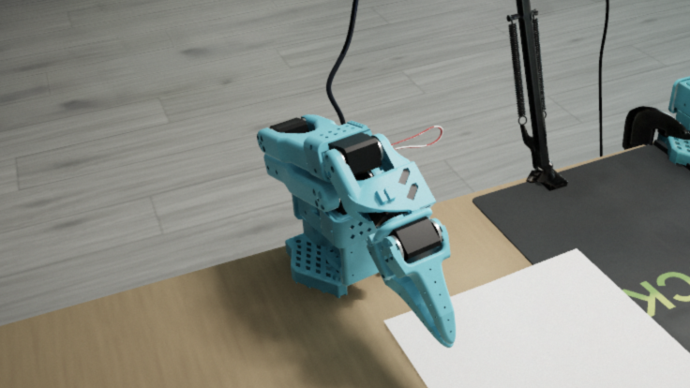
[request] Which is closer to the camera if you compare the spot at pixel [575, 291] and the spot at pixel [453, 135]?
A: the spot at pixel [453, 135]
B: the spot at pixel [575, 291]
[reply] B: the spot at pixel [575, 291]
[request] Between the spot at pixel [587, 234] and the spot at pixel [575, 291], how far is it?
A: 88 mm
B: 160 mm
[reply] A: 88 mm
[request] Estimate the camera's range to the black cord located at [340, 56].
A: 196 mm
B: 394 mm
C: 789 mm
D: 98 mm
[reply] C: 789 mm
